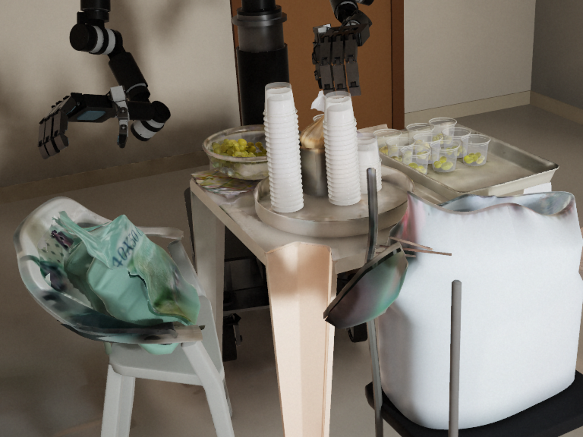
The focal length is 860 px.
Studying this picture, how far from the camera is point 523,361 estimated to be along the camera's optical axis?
1629mm

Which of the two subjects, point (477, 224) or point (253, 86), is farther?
point (253, 86)

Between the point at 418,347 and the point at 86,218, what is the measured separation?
3.238 ft

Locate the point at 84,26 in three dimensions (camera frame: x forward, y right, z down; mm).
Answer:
(2308, -557, -519)

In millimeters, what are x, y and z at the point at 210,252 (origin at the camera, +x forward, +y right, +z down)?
(2304, -218, 91)

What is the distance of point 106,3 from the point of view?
2.350m

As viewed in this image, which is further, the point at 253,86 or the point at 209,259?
the point at 253,86

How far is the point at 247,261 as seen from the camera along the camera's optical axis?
2.855 meters

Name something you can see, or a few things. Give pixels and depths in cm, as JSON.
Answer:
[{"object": "dark curved shell", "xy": [389, 269], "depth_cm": 136.4}, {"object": "plastic cup", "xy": [339, 103], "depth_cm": 186.3}, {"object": "chair", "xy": [565, 407], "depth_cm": 168.7}, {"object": "green plastic bag", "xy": [128, 266], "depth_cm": 186.9}]

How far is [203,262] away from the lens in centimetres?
231.1

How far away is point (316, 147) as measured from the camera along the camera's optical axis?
6.505 feet

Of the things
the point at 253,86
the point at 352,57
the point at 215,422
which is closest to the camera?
the point at 215,422

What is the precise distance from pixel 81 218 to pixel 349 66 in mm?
771

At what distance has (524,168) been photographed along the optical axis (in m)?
2.103

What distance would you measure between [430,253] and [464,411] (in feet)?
1.161

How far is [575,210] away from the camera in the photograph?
5.419 ft

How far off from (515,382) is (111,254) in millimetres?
882

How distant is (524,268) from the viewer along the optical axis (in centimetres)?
153.9
